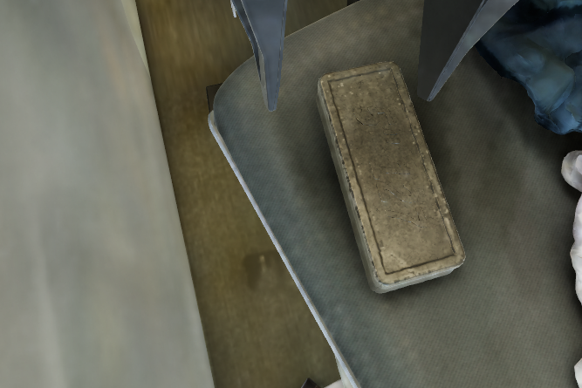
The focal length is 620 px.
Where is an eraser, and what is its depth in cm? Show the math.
Location: (406, 230)
Opposite edges: (357, 67), (420, 282)
Size in pixels = √((420 − 357)² + (282 − 67)²) = 224 px
Actual size ≈ 12.8 cm
Distance from the camera = focal length × actual size / size in pixels = 620 × 12.8 / 224 = 35.4 cm
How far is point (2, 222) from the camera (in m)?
0.424
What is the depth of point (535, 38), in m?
0.361
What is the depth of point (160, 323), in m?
0.772
